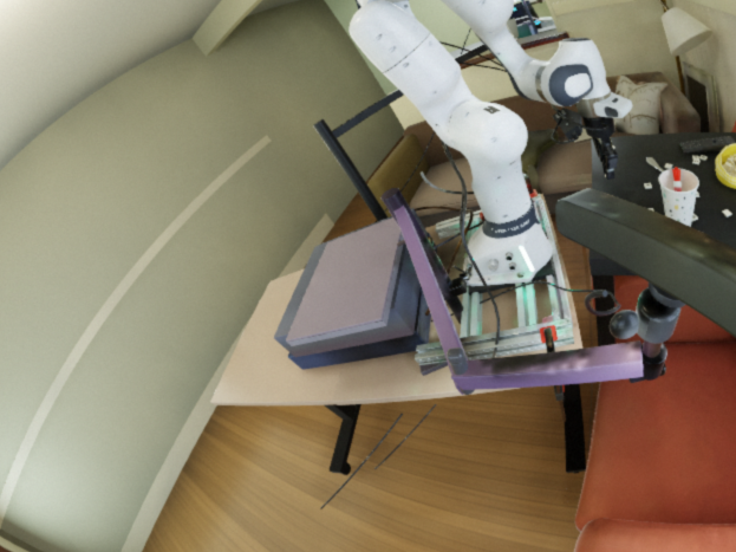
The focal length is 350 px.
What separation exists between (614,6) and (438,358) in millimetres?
2267

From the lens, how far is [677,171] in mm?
467

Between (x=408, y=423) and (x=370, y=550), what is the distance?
65.2 cm

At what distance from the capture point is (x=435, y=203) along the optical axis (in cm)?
214.4

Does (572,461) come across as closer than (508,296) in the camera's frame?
No

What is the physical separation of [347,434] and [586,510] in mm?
1208

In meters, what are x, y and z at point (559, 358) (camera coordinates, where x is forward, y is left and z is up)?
(0.251, -0.158, -0.067)

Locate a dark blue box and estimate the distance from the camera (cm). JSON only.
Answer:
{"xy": [319, 358], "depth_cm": 90.4}

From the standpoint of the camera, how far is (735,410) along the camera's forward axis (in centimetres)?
47.8

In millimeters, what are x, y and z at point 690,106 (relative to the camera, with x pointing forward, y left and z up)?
(938, -1411, 802)

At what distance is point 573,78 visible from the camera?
0.511 m

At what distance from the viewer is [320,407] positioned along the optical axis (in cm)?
200.0

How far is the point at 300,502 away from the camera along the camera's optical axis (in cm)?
154.9

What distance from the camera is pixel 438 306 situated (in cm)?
41.9

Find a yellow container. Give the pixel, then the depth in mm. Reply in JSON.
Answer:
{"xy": [735, 184], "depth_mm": 445}

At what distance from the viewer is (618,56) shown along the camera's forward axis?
1455 millimetres

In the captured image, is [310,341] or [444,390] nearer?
[444,390]

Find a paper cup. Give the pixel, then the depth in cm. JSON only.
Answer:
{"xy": [685, 207], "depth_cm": 45.7}

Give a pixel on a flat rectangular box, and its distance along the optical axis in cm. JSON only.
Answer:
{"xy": [327, 305], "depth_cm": 78.4}

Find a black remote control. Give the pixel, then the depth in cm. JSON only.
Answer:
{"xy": [699, 145], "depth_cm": 57.5}

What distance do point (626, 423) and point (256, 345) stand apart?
123.1cm

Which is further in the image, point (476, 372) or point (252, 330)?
point (252, 330)
